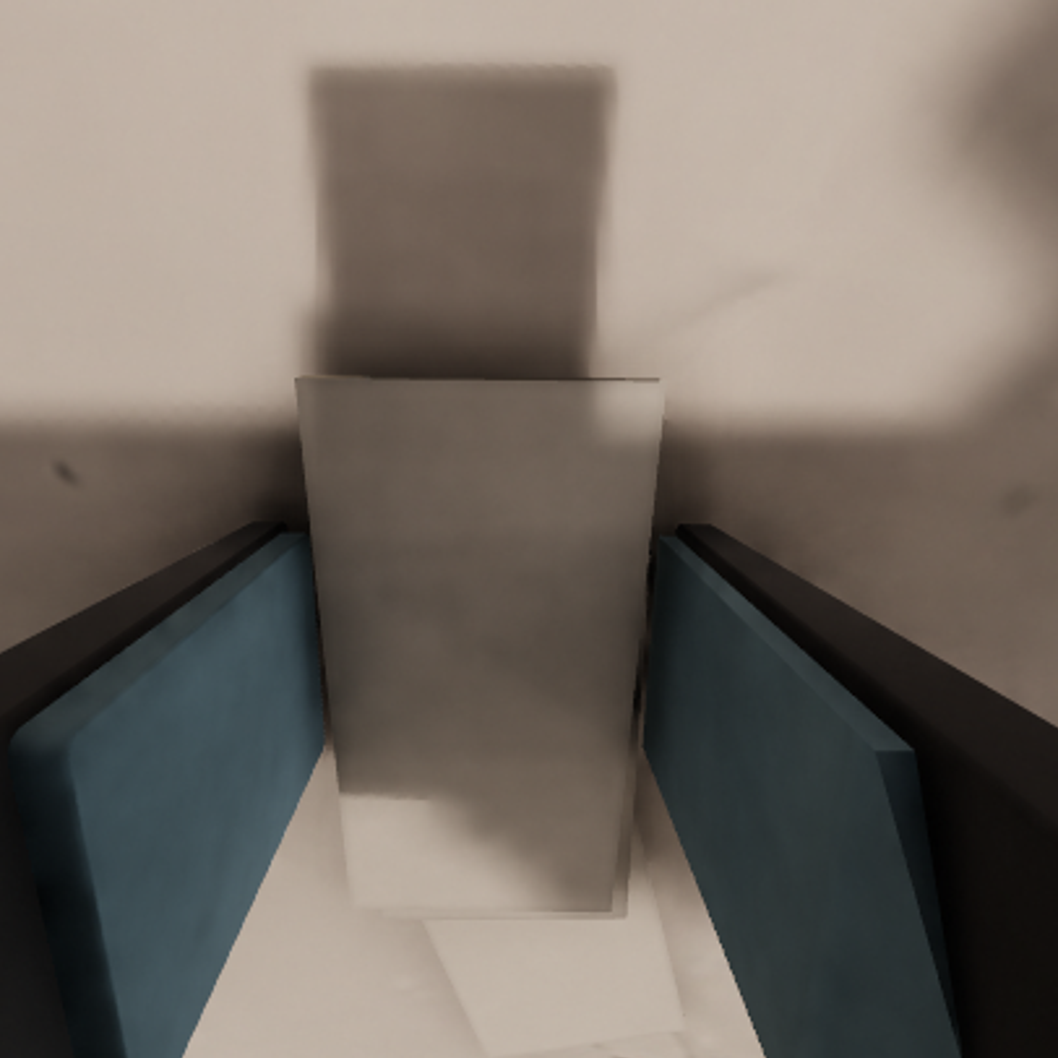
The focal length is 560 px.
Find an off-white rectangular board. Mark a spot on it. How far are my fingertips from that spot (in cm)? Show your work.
Where the fingertips would meet: pixel (481, 645), depth ≈ 6.8 cm
Off-white rectangular board: pixel (459, 616), depth ≈ 6.2 cm
Forward = object depth - fingertip depth = 6.2 - 6.8 = -0.6 cm
Right of the fingertips ≈ -0.2 cm
Down from the fingertips ≈ -0.5 cm
Total distance = √(forward² + right² + down²) = √((-0.6)² + (-0.2)² + (-0.5)²) = 0.8 cm
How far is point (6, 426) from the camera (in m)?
0.061
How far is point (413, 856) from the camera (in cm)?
7.4
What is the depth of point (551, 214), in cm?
5.3
